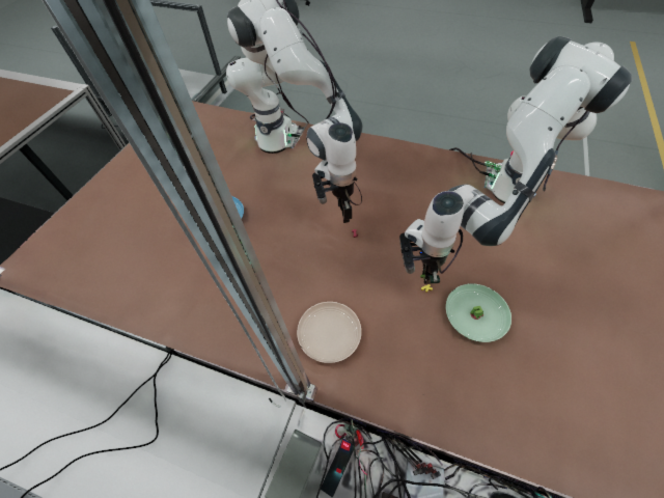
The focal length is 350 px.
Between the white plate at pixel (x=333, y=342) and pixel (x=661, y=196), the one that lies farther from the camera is pixel (x=661, y=196).
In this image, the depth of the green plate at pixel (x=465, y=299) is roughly 115.7 cm.
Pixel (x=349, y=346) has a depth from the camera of 107.8 cm.
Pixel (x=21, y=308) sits 120.7 cm from the camera.
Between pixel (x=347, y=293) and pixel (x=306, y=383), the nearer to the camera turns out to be pixel (x=306, y=383).
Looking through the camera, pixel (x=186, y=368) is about 107.0 cm away.
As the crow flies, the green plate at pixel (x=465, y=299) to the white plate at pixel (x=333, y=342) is 45.8 cm.
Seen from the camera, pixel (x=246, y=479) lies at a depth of 90.1 cm.
